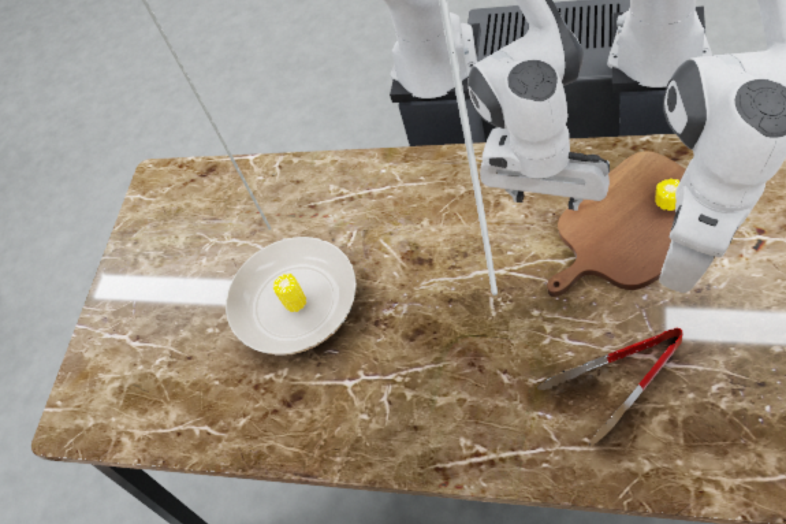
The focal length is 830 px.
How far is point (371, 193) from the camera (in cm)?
165.6
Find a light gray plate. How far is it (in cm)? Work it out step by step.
Pixel: (320, 259)
Opposite edges: (226, 295), (354, 295)
Size in pixels = 354 - 226 = 128 px
Physical size ≈ 24.5 cm
Distance = focal length × physical size / size in pixels = 830 × 24.5 / 128 = 158.9 cm
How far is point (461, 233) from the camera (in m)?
1.539
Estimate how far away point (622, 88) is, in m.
1.619
